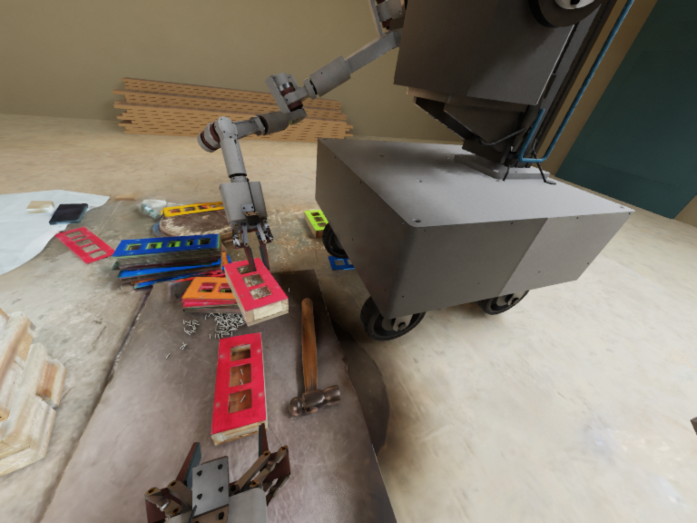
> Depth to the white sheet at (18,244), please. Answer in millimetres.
about 805 millimeters
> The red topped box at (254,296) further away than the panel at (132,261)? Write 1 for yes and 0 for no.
0
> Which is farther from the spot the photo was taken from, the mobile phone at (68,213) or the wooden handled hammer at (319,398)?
the mobile phone
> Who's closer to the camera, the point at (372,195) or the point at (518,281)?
the point at (372,195)
